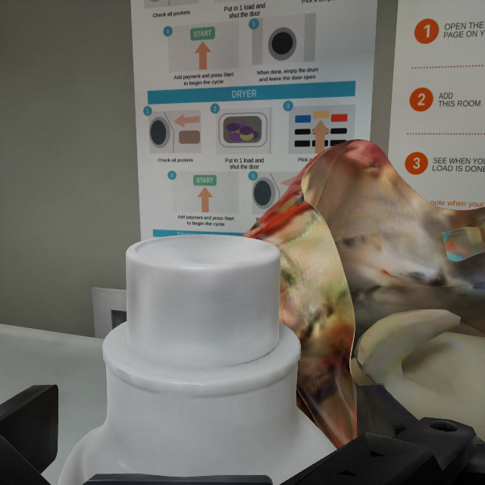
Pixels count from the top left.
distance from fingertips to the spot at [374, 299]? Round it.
0.44 m

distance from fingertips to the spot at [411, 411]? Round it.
0.26 m

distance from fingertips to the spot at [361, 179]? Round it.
0.36 m

